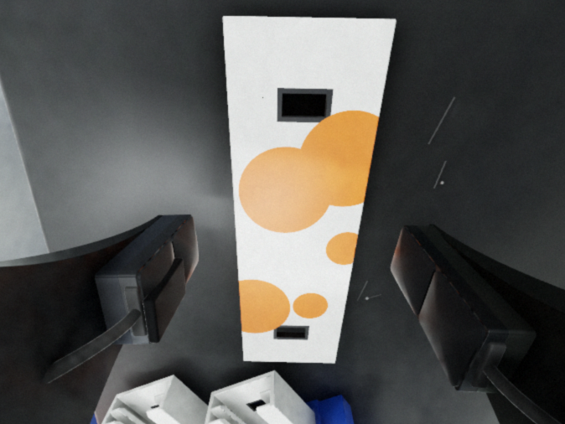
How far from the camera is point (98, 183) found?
120mm

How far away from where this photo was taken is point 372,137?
9.1cm

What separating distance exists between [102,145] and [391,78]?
0.116 metres

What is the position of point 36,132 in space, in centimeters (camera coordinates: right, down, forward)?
(-9.9, -3.2, 11.0)

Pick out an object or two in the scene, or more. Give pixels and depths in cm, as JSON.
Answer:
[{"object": "white orange-spotted panel", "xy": [288, 228], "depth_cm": 10.8}]

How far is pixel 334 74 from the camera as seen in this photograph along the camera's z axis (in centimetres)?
8.2

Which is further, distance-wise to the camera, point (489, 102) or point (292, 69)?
point (489, 102)

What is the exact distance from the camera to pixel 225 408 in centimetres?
17.0

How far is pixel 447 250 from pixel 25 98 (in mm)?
157

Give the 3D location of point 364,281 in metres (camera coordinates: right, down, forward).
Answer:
(0.043, 0.036, 0.147)

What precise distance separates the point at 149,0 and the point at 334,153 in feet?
0.260

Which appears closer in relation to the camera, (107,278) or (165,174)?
(107,278)

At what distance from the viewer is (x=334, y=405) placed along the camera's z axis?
191 millimetres

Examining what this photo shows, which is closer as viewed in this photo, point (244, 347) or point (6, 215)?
point (244, 347)

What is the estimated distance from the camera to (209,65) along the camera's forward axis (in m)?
0.099

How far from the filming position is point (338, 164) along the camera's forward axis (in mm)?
96

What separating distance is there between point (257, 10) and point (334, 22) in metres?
0.031

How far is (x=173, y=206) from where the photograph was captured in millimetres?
126
